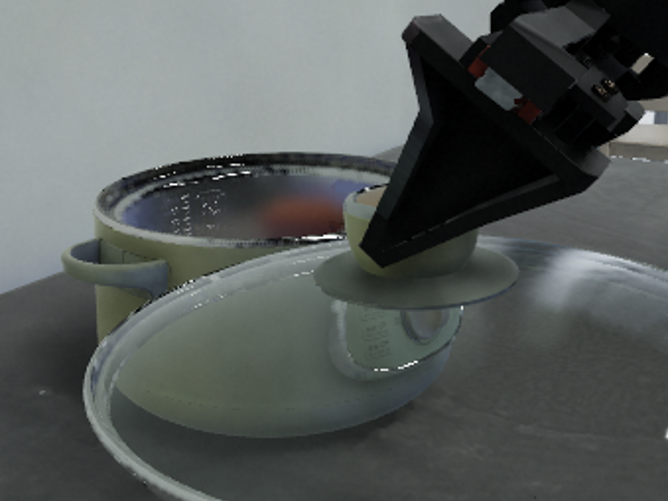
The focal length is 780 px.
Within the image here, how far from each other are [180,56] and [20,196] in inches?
10.23

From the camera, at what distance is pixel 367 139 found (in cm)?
127.1

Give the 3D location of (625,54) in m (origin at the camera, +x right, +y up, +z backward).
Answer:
(0.080, 0.054, -0.224)

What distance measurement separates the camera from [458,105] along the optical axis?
0.222m

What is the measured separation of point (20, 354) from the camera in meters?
0.600

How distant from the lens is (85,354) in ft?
1.968

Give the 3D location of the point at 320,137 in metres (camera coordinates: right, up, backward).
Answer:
(-0.022, 0.167, -1.152)

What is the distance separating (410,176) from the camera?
0.235 m

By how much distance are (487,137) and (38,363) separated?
0.466 metres

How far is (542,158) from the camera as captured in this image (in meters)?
0.191

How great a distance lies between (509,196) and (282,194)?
434 millimetres

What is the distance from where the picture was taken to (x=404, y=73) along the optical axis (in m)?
1.343

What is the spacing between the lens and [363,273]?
0.272 meters
